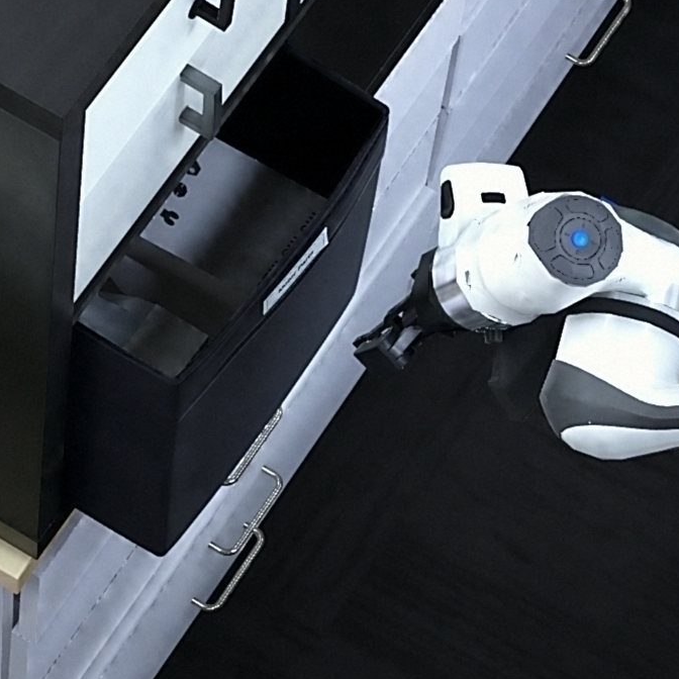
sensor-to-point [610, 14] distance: 5.9 meters
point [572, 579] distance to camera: 5.5 meters
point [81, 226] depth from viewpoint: 4.1 meters
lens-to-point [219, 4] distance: 4.0 meters
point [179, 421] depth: 4.3 meters
